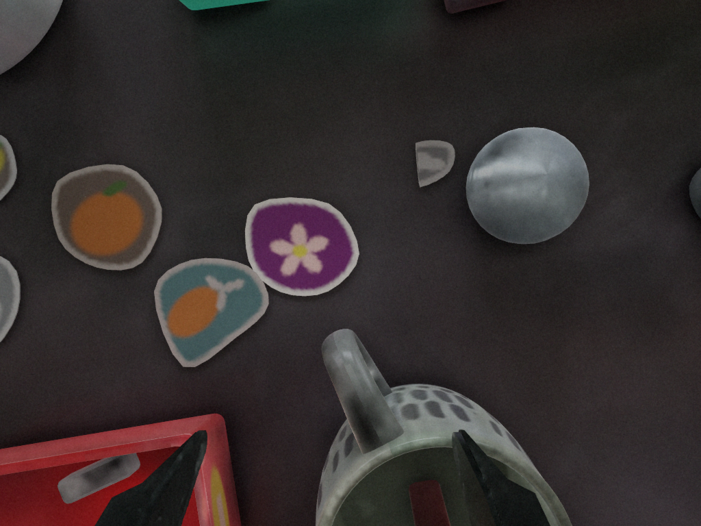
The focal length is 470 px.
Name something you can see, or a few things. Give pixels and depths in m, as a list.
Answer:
- grey eraser (115, 472): 0.247 m
- sticker (197, 333): 0.262 m
- dark reddish bar (434, 514): 0.223 m
- grey ball (504, 183): 0.210 m

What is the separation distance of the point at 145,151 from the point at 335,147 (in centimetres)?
10.8

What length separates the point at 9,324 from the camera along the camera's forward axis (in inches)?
10.43

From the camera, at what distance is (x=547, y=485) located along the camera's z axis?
167mm

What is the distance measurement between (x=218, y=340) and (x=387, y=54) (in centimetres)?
18.6

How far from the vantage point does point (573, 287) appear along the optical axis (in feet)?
0.85

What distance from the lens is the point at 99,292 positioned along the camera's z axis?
266 mm

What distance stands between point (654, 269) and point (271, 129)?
22.5cm

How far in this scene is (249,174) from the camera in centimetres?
26.5

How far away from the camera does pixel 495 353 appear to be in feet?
0.85

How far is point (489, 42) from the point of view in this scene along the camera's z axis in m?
0.26

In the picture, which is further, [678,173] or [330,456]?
[678,173]

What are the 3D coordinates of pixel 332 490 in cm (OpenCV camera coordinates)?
(-0.7, 8.5, 17.5)

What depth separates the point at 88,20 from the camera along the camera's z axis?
10.69 inches

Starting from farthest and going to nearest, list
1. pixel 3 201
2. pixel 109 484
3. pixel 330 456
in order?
pixel 3 201 > pixel 109 484 > pixel 330 456

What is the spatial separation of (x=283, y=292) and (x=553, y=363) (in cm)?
15.3

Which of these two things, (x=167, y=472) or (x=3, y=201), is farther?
(x=3, y=201)

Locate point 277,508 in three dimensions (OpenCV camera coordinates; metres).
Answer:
(-0.040, 0.135, 0.259)
